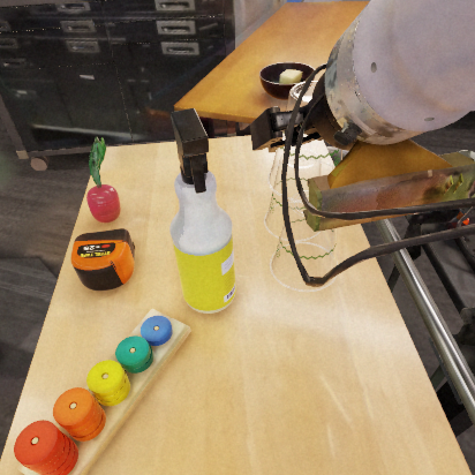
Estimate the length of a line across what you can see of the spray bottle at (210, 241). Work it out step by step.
Actual size ≈ 6.5 cm
Edges: (173, 244), (232, 240)
Size in pixels = √((232 - 173)² + (244 - 240)²) = 59 px
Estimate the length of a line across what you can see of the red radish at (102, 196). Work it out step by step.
Actual size ≈ 11.0 cm
Edges: (90, 151), (109, 222)
Size in pixels = √((109 - 90)² + (222 - 151)²) = 73 px
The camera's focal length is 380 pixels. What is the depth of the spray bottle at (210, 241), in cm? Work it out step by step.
Depth = focal length × actual size / size in pixels = 380 × 6.5 / 59 = 41.9 cm
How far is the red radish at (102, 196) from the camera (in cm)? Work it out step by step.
Depth = focal length × actual size / size in pixels = 380 × 11.0 / 73 = 57.3 cm
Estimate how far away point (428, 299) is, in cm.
50.6
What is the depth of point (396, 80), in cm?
20.0
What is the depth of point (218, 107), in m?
1.184
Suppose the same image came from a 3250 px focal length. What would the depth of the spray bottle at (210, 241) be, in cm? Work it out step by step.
Depth = focal length × actual size / size in pixels = 3250 × 6.5 / 59 = 358.1 cm
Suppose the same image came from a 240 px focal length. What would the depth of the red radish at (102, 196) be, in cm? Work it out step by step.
Depth = focal length × actual size / size in pixels = 240 × 11.0 / 73 = 36.2 cm
